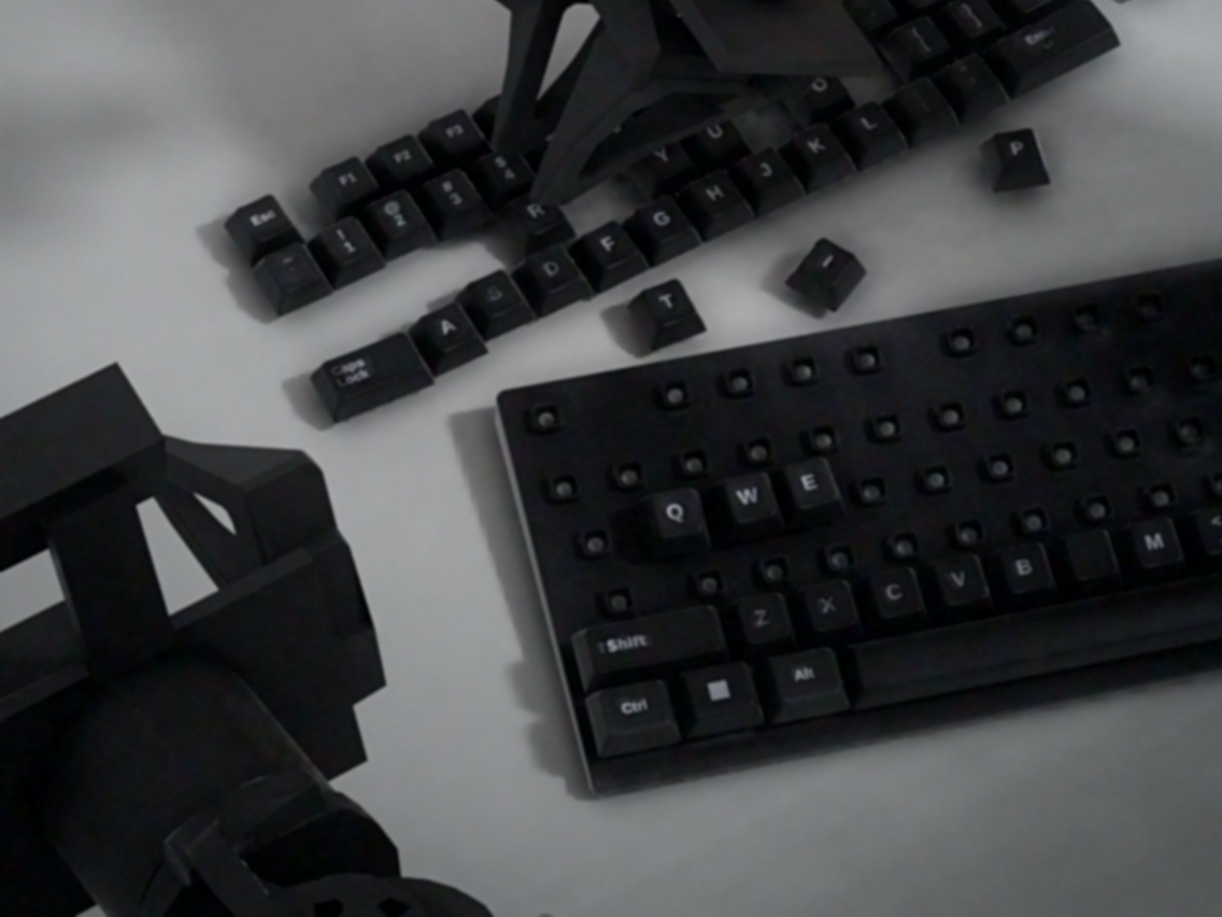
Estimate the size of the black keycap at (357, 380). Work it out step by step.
Actual span ≈ 3.2 cm
Edges: (319, 396), (420, 356)
Span in pixels = √((420 - 319)² + (396 - 356)²) = 109 px
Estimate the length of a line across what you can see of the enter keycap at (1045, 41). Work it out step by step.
Actual span ≈ 1.8 cm
Edges: (1036, 22), (1062, 74)
Span in pixels = √((1062 - 1036)² + (74 - 22)²) = 58 px
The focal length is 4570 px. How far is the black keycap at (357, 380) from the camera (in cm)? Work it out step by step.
Depth = focal length · actual span / span in pixels = 4570 · 3.2 / 109 = 134.2 cm
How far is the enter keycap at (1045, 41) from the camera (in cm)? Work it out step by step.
Depth = focal length · actual span / span in pixels = 4570 · 1.8 / 58 = 141.8 cm
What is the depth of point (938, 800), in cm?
127.0
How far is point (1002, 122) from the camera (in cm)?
140.2
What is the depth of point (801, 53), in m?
1.274
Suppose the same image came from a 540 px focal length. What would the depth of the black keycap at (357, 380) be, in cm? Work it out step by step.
Depth = focal length · actual span / span in pixels = 540 · 3.2 / 109 = 15.9 cm
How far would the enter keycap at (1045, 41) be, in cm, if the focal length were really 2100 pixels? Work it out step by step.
Depth = focal length · actual span / span in pixels = 2100 · 1.8 / 58 = 65.2 cm
